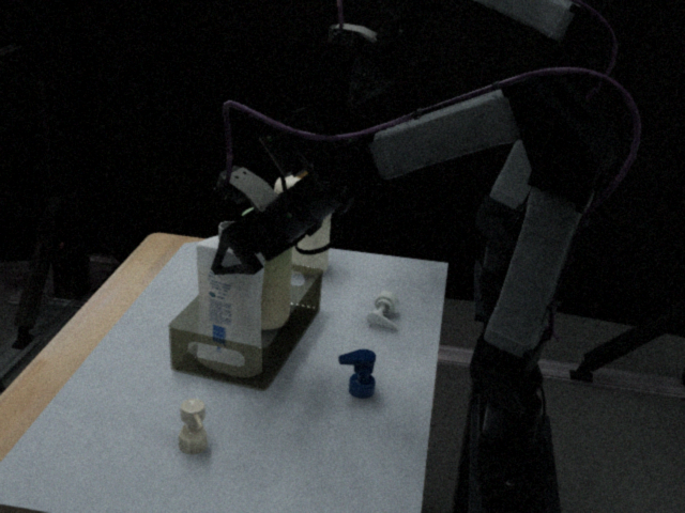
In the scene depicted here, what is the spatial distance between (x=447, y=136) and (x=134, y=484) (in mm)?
536

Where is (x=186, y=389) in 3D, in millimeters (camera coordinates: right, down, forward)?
(-214, 184, 1116)

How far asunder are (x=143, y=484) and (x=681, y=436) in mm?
1578

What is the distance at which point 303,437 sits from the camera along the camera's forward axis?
40.92 inches

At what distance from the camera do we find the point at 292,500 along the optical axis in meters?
0.936

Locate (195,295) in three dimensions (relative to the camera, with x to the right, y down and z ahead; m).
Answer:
(-0.246, 0.065, 1.354)

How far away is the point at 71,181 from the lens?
2280 millimetres

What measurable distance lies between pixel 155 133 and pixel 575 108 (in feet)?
5.895

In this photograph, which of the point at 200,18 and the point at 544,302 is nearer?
the point at 544,302

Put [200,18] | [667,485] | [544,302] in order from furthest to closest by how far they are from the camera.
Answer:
[200,18], [667,485], [544,302]

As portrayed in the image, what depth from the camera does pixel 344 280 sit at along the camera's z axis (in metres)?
1.438

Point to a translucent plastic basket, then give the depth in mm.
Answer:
(257, 363), 1099 mm

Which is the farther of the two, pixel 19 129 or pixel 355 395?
pixel 19 129

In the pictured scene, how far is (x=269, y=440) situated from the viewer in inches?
40.52

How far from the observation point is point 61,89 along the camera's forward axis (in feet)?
7.086

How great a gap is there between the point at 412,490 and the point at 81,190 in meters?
1.692

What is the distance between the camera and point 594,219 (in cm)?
245.2

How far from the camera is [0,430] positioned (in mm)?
1045
